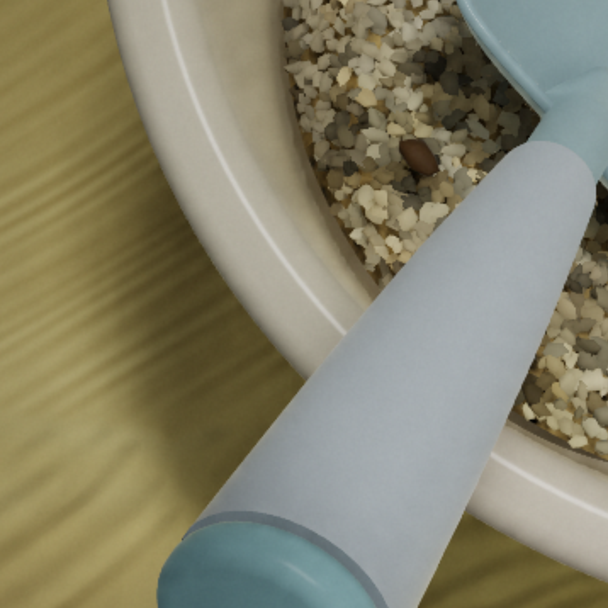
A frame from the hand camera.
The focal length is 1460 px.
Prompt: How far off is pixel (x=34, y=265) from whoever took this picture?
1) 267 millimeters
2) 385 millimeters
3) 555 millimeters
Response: 2

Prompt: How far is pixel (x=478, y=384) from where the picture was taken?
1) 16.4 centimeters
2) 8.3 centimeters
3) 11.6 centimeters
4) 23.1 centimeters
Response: 1

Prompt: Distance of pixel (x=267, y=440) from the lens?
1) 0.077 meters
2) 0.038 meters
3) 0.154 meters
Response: 3

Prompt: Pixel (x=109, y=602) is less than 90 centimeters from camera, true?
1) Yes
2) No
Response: 1

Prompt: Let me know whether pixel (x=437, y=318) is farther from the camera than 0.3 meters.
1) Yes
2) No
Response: 2

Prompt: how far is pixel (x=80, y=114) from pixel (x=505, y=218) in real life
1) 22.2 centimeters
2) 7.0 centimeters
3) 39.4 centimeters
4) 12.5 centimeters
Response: 1

